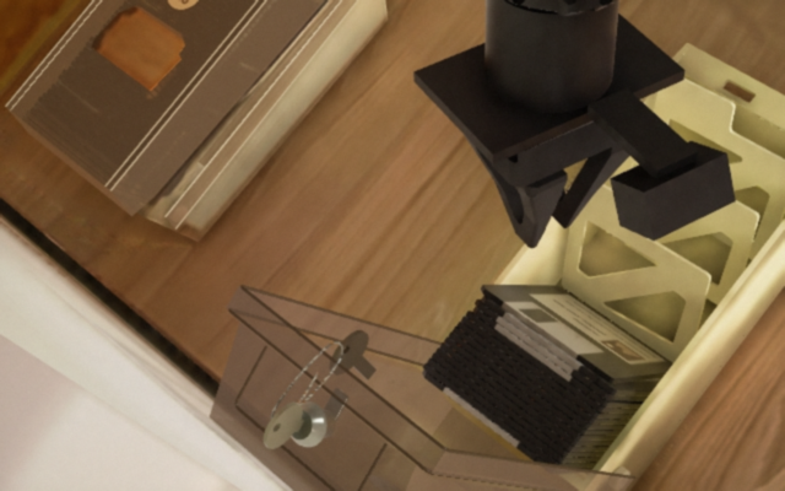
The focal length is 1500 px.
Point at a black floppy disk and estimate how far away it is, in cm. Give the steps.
Pixel: (556, 318)
Edge pixels: (511, 284), (650, 379)
Apparent size = sqrt((650 - 511)^2 + (379 - 284)^2) = 168 px
Physical size ≈ 9.4 cm
Distance from the camera = focal length * physical size / apparent size = 1500 * 9.4 / 168 = 83.9 cm
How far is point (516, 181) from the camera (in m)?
0.659
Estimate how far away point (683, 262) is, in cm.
79.7
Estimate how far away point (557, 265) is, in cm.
87.9
